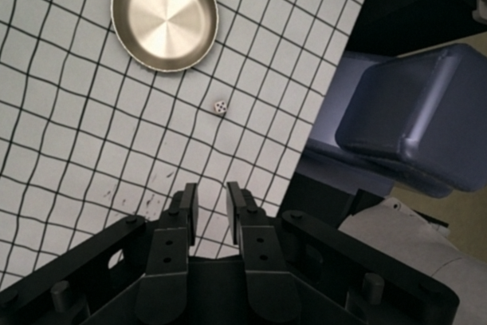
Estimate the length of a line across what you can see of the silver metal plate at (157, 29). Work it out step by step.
Physical size ≈ 13.7 cm
Edges: (110, 13), (218, 13)
Apparent size = 218 - 110 = 108 px
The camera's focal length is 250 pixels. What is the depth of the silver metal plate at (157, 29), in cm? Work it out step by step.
Distance = focal length · physical size / apparent size = 250 · 13.7 / 108 = 31.7 cm
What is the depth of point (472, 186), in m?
0.439
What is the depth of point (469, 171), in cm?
42.9
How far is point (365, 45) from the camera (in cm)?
63.4
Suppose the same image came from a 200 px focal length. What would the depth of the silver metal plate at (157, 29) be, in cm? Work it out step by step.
Distance = focal length · physical size / apparent size = 200 · 13.7 / 108 = 25.4 cm
